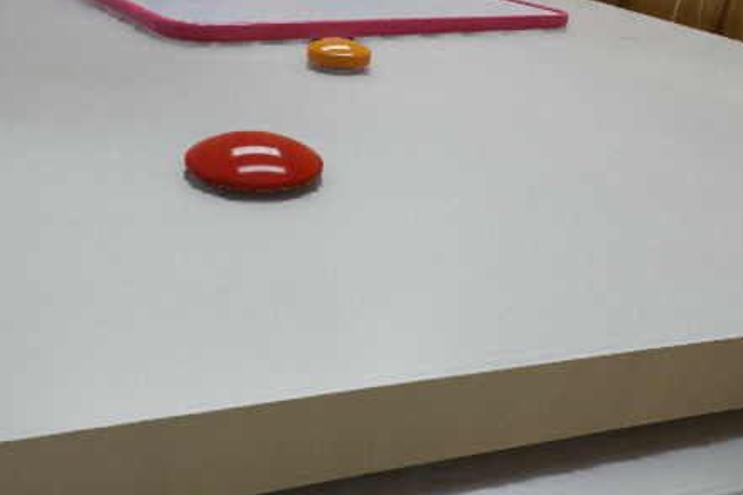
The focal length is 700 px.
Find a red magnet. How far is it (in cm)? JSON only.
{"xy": [238, 157], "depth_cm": 18.6}
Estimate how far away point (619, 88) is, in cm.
33.7
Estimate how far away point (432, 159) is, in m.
0.22
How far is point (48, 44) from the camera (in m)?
0.31
